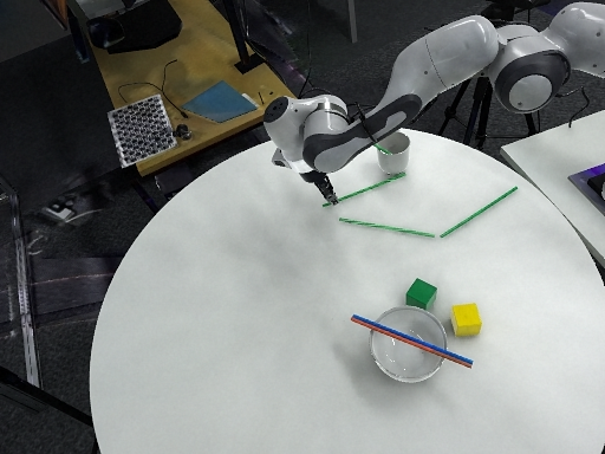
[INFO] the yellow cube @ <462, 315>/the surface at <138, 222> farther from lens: the surface at <138, 222>
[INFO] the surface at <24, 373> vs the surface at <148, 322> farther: the surface at <24, 373>
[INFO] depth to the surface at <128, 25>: 7.0 ft
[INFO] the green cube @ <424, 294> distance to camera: 3.3 ft
